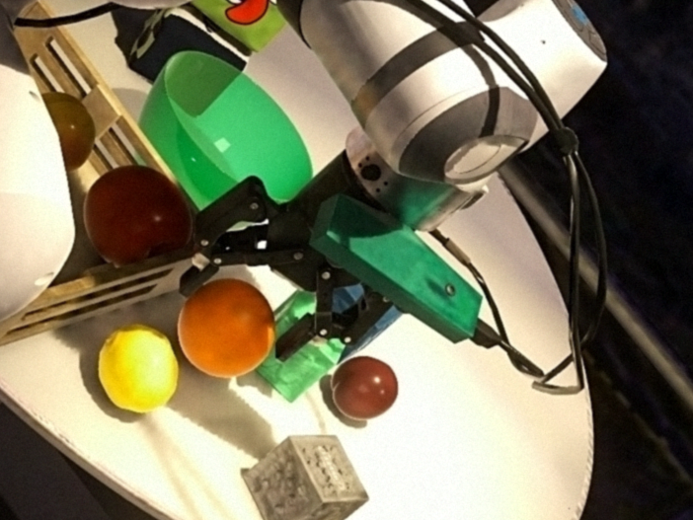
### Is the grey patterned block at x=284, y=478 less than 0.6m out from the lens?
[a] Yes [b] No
[b] No

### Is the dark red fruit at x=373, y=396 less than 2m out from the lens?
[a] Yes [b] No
[a] Yes

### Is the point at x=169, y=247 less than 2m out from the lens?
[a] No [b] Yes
[b] Yes

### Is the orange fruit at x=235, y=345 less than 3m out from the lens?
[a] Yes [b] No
[a] Yes

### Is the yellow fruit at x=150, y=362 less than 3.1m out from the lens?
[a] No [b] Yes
[b] Yes

